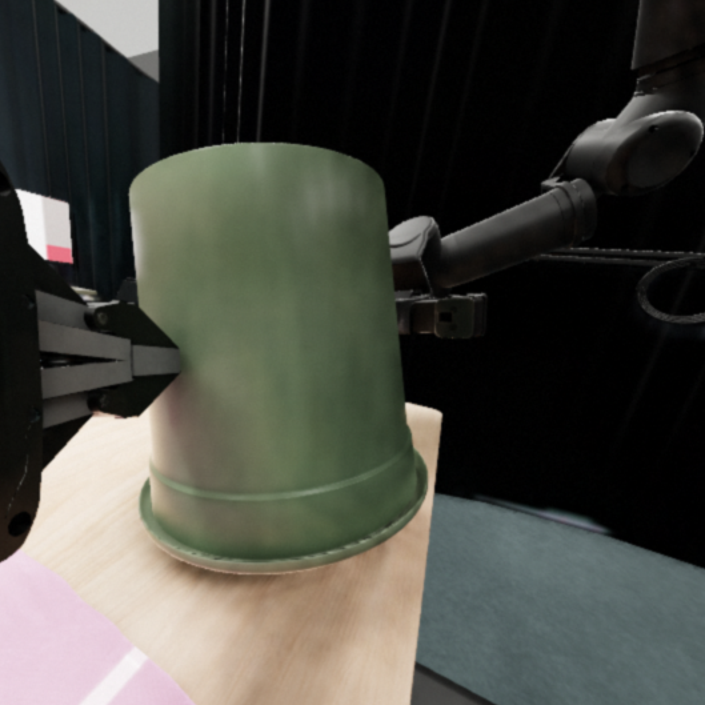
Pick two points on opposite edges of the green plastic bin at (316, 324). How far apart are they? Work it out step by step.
Actual size: about 19.9 cm
Opposite edges: (273, 142), (284, 572)
Size in the image = sqrt((284 - 273)^2 + (572 - 142)^2) = 430 px
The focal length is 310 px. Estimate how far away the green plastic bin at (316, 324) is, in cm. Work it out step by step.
Depth = focal length * actual size / size in the image = 310 * 19.9 / 430 = 14.3 cm
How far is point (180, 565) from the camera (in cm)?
19.0
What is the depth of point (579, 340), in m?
1.116
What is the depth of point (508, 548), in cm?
113.5
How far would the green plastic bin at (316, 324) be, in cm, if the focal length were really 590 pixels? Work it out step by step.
Depth = focal length * actual size / size in the image = 590 * 19.9 / 430 = 27.3 cm
